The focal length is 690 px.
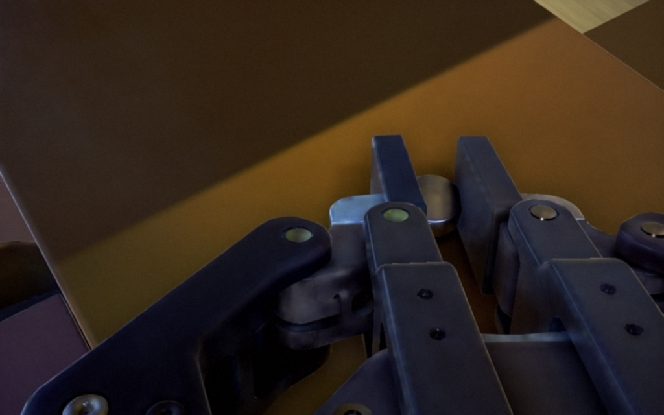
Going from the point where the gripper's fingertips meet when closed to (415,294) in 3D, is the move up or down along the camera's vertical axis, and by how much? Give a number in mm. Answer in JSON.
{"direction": "down", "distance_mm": 21}

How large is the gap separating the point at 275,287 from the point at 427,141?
0.305 ft

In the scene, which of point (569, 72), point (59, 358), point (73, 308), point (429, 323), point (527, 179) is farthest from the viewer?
point (59, 358)

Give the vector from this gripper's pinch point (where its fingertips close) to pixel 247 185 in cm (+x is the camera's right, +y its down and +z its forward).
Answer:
(-4.5, 0.3, 1.0)

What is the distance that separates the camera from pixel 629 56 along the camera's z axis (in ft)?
1.733

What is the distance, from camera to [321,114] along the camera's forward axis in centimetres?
19.8

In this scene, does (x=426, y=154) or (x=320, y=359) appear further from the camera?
(x=426, y=154)

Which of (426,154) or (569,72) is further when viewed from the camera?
(569,72)

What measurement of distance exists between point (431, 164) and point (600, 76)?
0.064m

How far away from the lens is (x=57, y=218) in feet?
0.575

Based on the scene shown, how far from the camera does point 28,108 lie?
199mm

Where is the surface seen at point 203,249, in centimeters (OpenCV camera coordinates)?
(-3.1, 1.0, 16.9)

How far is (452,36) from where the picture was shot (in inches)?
8.60

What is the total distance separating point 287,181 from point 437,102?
52 mm

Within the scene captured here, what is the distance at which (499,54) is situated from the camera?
213 millimetres

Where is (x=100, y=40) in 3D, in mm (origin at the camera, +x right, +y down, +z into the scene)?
(-73, -52, 218)

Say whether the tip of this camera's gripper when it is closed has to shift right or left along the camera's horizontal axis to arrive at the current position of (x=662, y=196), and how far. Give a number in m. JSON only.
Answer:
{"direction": "right", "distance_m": 0.062}

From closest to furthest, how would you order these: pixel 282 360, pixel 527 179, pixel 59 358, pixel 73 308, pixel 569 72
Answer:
pixel 282 360 → pixel 73 308 → pixel 527 179 → pixel 569 72 → pixel 59 358

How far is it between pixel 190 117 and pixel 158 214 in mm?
35

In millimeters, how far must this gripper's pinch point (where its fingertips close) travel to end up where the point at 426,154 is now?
18

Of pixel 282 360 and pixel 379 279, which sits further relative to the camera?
pixel 282 360

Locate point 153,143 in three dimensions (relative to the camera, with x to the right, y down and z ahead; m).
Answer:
(-0.049, -0.018, 0.191)

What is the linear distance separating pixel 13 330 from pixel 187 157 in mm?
246

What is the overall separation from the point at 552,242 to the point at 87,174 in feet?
0.403

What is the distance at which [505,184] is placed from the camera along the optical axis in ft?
0.469

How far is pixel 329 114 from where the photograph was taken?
0.198 m

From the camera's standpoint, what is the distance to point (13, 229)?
0.705 meters
